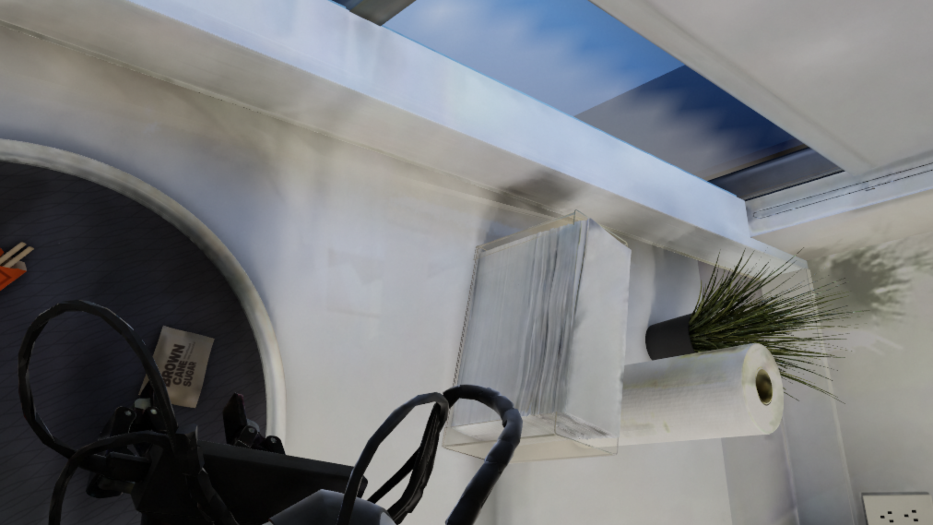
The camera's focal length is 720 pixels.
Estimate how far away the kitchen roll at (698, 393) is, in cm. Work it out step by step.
True span ~ 10.0 cm
Edge pixels: (696, 353), (702, 439)
Apparent span = sqrt((702 - 696)**2 + (439 - 353)**2) = 86 px
Depth = focal length * true span / apparent span = 720 * 10.0 / 86 = 83.7 cm
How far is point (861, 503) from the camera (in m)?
1.335
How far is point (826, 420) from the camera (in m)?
1.393
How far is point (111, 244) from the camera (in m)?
0.620
